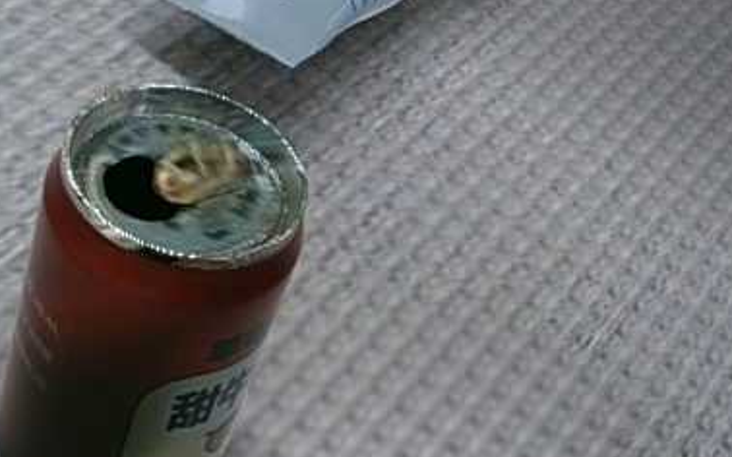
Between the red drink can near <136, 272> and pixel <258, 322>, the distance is 3.1 cm.
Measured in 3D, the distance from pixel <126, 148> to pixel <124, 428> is 5.7 cm.
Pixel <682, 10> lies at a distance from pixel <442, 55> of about 10.6 cm.
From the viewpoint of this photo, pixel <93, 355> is 30.5 cm away.
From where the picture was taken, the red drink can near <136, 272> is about 29.0 cm away.
